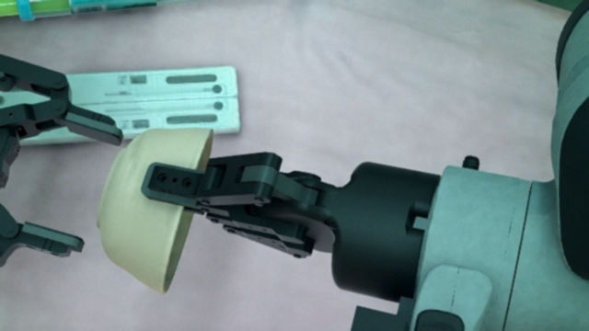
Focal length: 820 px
(1) I want to know how far the beige bowl at (149, 254) is from the camera. Measure in cm. Answer in a sentence.
Solution: The depth at the beige bowl at (149, 254) is 50.1 centimetres.
(2) Estimate depth: the point at (541, 201). Measure in cm. Answer in a sentence.
Solution: The point at (541, 201) appears at a camera distance of 41.5 centimetres.
(3) Given 93 centimetres, is the point at (327, 186) nearer the camera than that? (Y/N)
Solution: Y
(4) How far is the point at (370, 21) from me, looking through this camera? Measure in cm. Answer in a sentence.
Solution: In this image, the depth of the point at (370, 21) is roughly 79.9 centimetres.
(5) What distance is the point at (500, 279) from the camera at? Measure in cm. Answer in a sentence.
Solution: The estimated depth of the point at (500, 279) from the camera is 40.5 centimetres.
(6) In three-dimensional space, how far apart are the point at (370, 21) and the beige bowl at (149, 254)? Measure in cm. Answer in a sentence.
Solution: The distance of the point at (370, 21) from the beige bowl at (149, 254) is about 39.2 centimetres.
(7) How far off is the point at (492, 167) from whoever took this picture? Measure in cm. Answer in a sentence.
Solution: The distance between the lens and the point at (492, 167) is 77.0 centimetres.
(8) Given the point at (537, 235) and the point at (155, 144), return the one farther from the camera. Answer in a sentence.
Solution: Of the two, the point at (537, 235) and the point at (155, 144), the farther is the point at (155, 144).
